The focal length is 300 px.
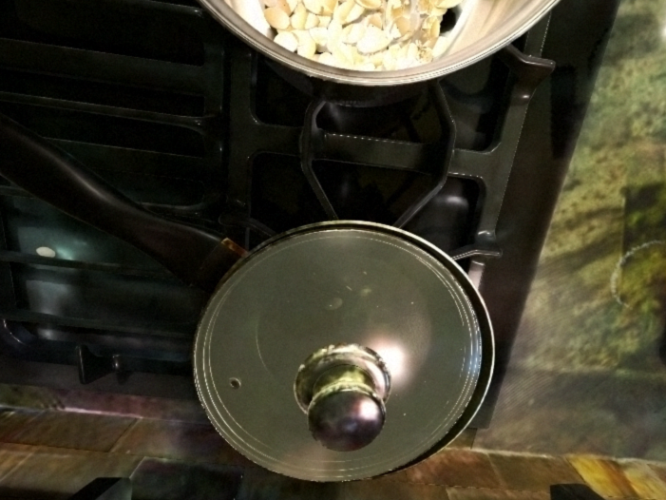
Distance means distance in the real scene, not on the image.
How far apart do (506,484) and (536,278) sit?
21.9 centimetres

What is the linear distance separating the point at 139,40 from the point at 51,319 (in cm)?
23.4

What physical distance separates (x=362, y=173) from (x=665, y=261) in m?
0.31

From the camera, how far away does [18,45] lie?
0.23 meters

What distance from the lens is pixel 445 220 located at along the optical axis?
272 millimetres

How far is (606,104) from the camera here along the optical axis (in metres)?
0.24

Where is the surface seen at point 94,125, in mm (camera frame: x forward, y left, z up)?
(261, 201, 105)

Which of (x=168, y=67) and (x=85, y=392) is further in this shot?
(x=85, y=392)

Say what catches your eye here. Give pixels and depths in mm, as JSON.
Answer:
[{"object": "glass pot lid", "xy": [363, 362], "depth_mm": 173}, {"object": "grate", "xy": [243, 90], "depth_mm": 227}]

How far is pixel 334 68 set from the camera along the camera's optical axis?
12.0cm

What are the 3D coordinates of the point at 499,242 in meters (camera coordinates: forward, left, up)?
(0.276, -0.159, 0.007)

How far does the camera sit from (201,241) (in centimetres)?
18.4

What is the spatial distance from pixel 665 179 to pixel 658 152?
26mm

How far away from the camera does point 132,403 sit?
33.3cm

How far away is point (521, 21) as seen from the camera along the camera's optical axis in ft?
0.37

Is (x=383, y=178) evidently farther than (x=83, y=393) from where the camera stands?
No

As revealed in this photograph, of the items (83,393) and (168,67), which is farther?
(83,393)

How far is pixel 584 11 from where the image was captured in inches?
9.01
